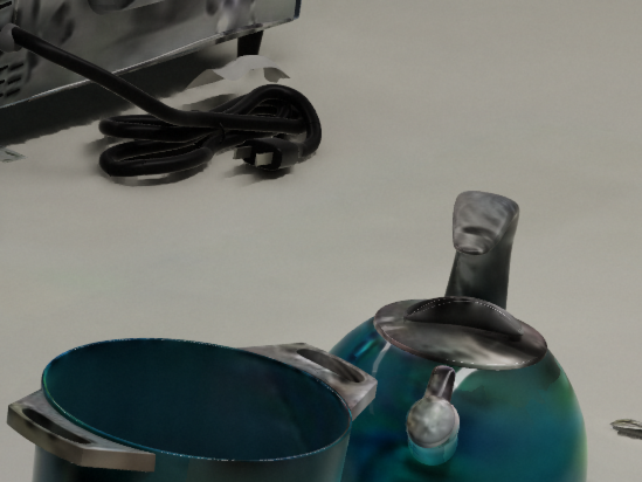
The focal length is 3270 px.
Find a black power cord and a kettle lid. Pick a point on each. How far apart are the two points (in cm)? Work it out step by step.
Black power cord: pixel (164, 118), depth ≈ 164.5 cm
Kettle lid: pixel (455, 324), depth ≈ 130.1 cm
Gap across the image ≈ 18.7 cm
Depth gap = 164.5 - 130.1 = 34.4 cm
Total distance = sqrt(gap across the image^2 + depth gap^2) = sqrt(18.7^2 + 34.4^2) = 39.2 cm
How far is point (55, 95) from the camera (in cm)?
175.6
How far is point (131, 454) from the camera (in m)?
1.119
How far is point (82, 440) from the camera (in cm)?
112.4
